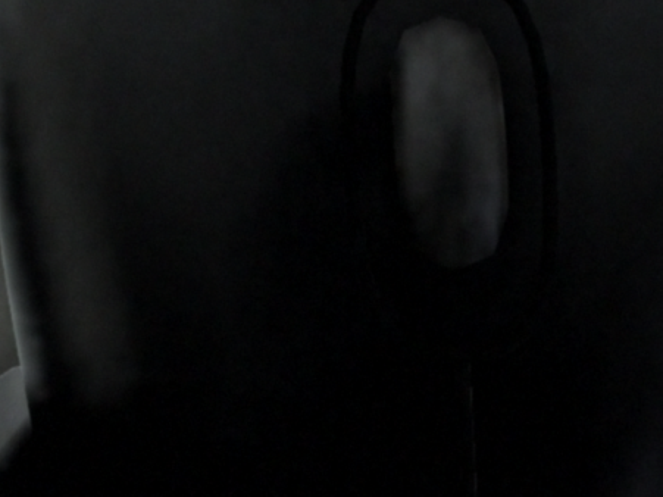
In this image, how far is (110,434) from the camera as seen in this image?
0.082 metres

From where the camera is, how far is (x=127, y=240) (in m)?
0.078

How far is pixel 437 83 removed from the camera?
0.243 ft

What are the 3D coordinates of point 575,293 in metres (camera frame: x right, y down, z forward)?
(0.014, 0.003, 0.077)

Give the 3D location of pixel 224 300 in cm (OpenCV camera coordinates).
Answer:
(-0.6, 0.3, 7.7)

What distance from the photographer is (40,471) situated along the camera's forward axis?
9.2 cm

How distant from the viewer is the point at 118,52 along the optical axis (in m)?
0.077

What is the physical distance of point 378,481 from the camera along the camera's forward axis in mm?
78

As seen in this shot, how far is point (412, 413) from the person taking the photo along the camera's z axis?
7.8 centimetres

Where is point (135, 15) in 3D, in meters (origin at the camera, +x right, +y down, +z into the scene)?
(-0.012, -0.014, 0.077)

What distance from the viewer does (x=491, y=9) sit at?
7.6 cm

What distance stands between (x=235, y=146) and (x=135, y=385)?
1.6 cm

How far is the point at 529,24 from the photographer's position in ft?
0.250
